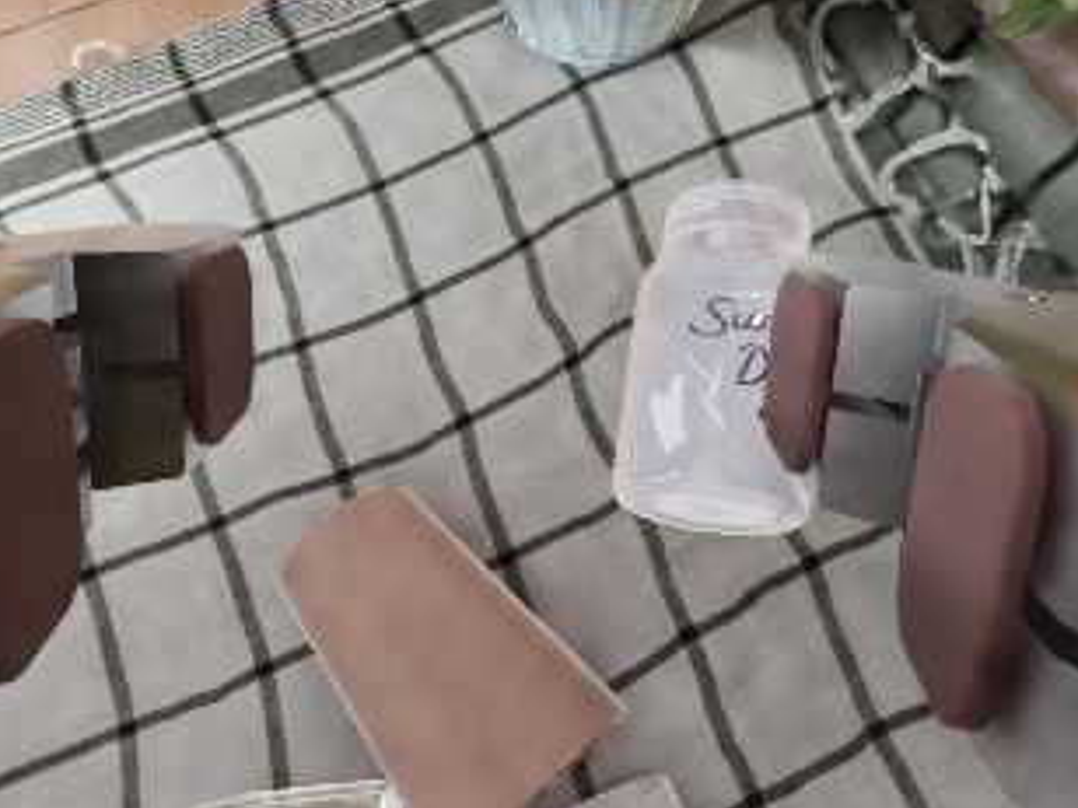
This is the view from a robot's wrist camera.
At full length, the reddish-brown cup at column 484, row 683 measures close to 4.4 inches.
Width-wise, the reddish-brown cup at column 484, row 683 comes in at 2.5 inches.
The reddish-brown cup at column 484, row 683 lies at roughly 9.9 inches from the camera.
